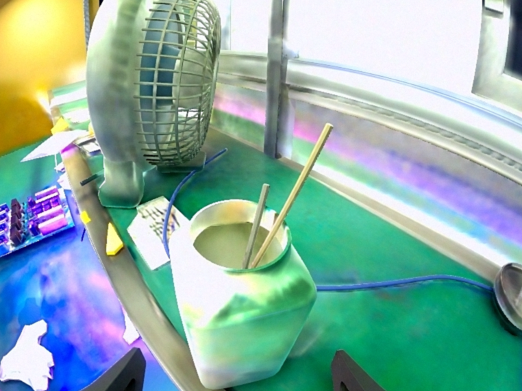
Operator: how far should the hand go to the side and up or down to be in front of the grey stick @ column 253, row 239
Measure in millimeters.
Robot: 7 millimeters right and 53 millimeters up
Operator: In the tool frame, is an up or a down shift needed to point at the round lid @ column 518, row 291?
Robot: down
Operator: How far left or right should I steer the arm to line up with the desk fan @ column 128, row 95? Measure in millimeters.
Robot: 95 millimeters left
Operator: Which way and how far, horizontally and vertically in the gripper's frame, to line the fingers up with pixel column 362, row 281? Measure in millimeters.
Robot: 104 millimeters right and 36 millimeters down
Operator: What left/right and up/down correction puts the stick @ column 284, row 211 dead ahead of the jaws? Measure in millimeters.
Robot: 17 millimeters right and 69 millimeters up
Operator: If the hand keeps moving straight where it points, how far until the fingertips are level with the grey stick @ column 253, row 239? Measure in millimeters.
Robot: 24 millimeters
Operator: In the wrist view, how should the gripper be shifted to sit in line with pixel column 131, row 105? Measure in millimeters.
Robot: 95 millimeters left and 105 millimeters up
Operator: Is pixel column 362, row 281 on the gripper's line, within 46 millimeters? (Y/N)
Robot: N
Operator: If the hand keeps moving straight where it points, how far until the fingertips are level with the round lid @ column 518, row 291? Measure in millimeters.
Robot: 21 millimeters
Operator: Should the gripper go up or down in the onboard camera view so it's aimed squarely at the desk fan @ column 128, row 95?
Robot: up
